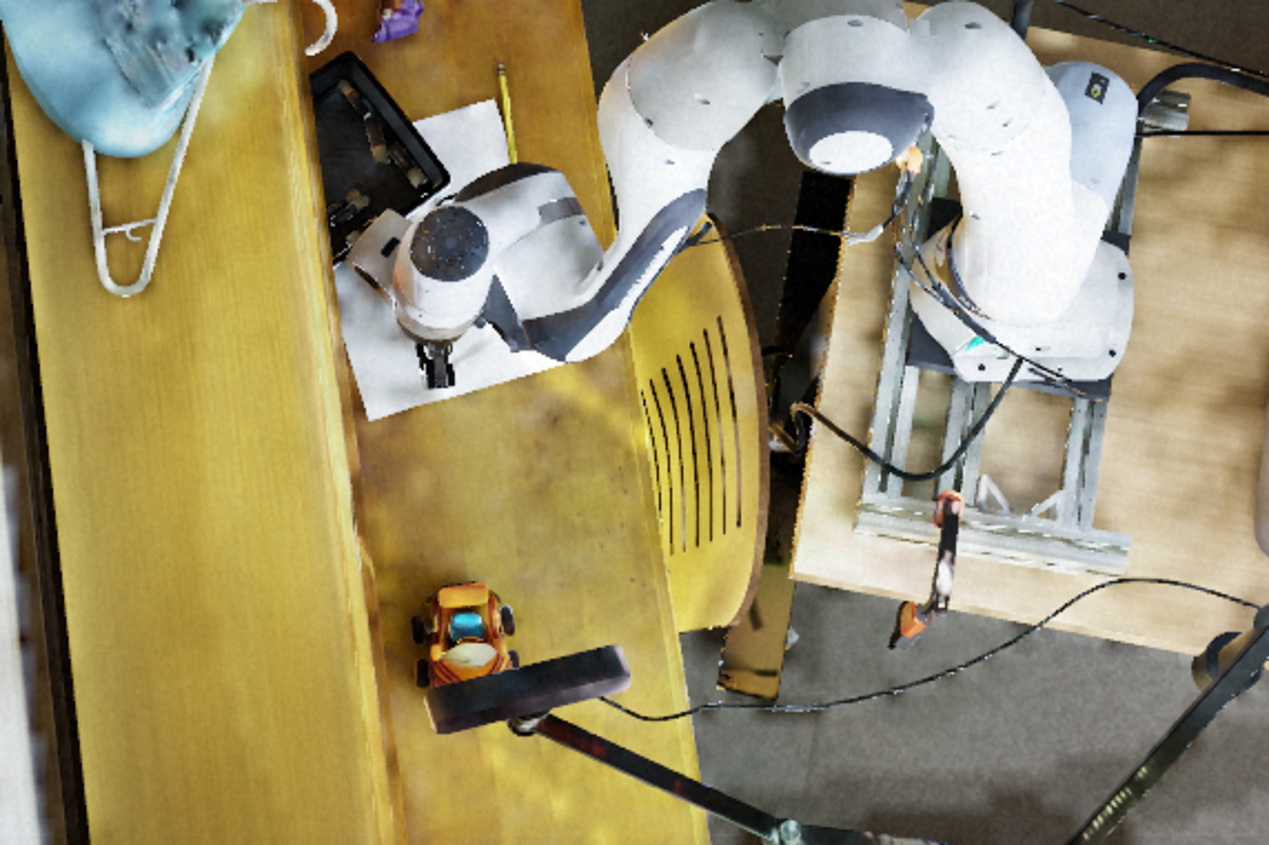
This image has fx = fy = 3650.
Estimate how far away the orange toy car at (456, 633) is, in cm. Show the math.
Actual size: about 9.7 cm
Edge pixels: (413, 639), (514, 626)
Size in the image = sqrt((514 - 413)^2 + (639 - 626)^2) = 102 px
Depth = focal length * actual size / size in the image = 3650 * 9.7 / 102 = 347.1 cm
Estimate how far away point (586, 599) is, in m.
3.518
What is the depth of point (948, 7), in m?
3.067
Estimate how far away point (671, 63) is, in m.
3.042
